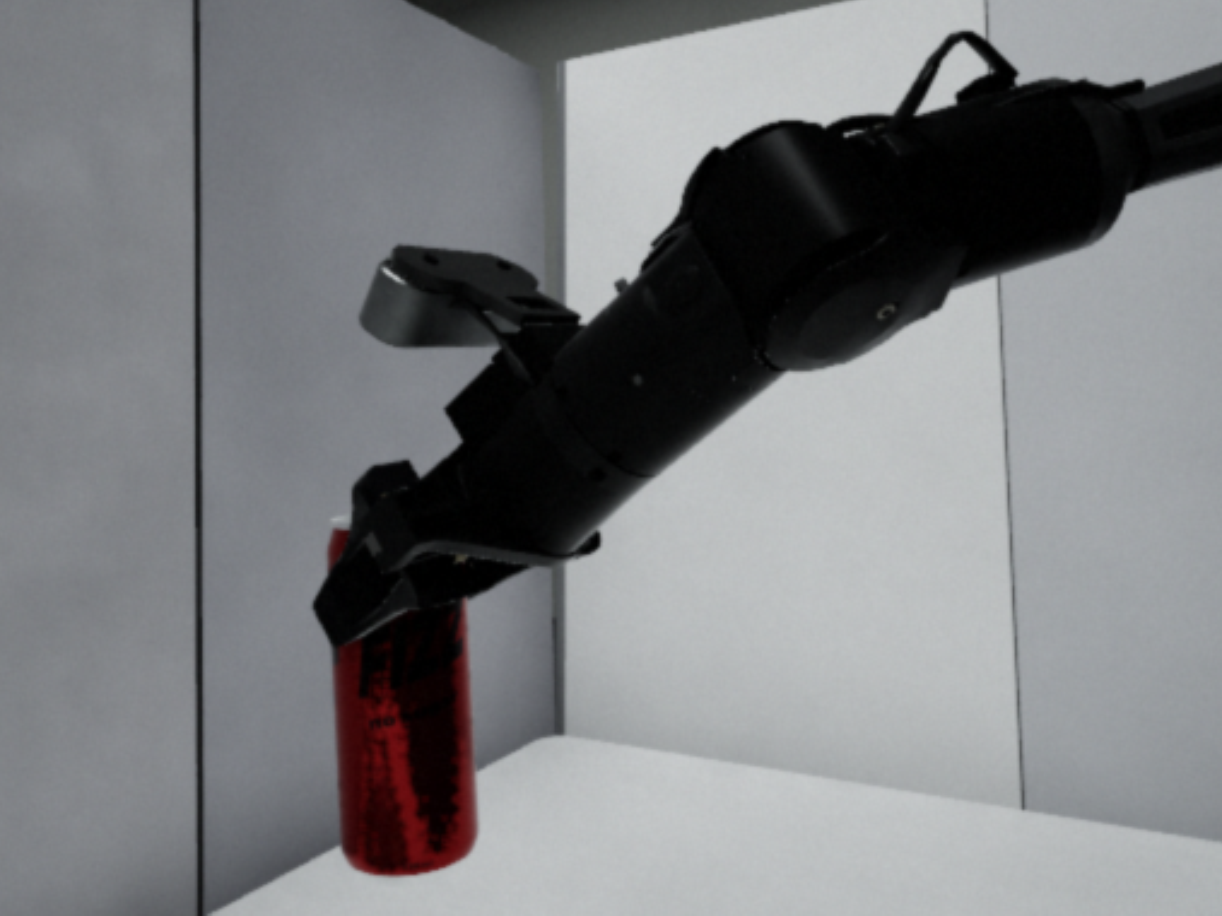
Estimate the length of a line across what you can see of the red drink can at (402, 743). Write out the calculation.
True size ≈ 5.6 cm
Endpoints: (335, 747), (474, 740)
Apparent size = √((474 - 335)² + (747 - 740)²) = 139 px
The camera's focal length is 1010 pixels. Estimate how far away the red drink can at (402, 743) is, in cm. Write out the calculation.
Distance from the camera = focal length · true size / apparent size = 1010 · 5.6 / 139 = 40.7 cm
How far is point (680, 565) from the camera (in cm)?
92.6
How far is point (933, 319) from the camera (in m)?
0.824
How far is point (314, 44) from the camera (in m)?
0.754
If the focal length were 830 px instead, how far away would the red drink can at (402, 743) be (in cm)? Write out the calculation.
Distance from the camera = focal length · true size / apparent size = 830 · 5.6 / 139 = 33.4 cm
